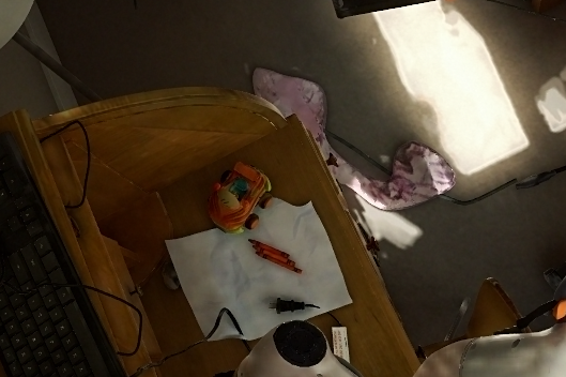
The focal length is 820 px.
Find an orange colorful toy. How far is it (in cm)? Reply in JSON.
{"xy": [235, 207], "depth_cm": 140.7}
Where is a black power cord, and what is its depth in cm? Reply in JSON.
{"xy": [139, 372], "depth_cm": 98.5}
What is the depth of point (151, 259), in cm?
145.8
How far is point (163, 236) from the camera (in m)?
1.464
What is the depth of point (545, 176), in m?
2.099
